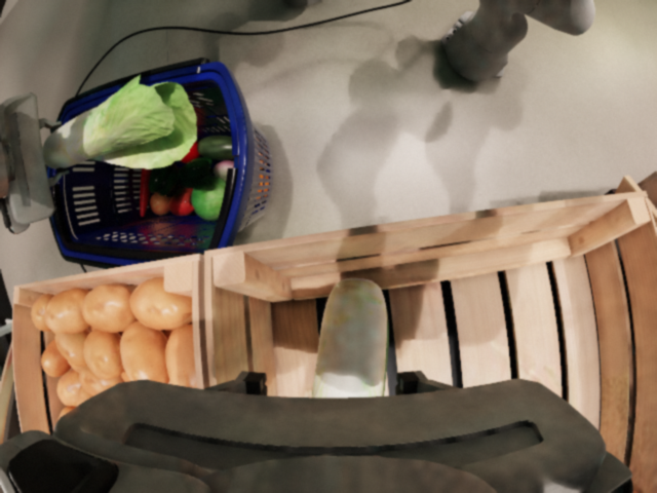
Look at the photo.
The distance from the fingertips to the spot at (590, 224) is 32.4 cm.
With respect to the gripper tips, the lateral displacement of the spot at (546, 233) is 23.9 cm right.
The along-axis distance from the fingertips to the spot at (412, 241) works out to 8.0 cm.
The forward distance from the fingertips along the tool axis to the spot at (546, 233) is 10.1 cm.
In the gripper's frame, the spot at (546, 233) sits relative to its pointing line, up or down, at 9.9 cm up.
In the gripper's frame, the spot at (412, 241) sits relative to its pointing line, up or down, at 8.8 cm up.
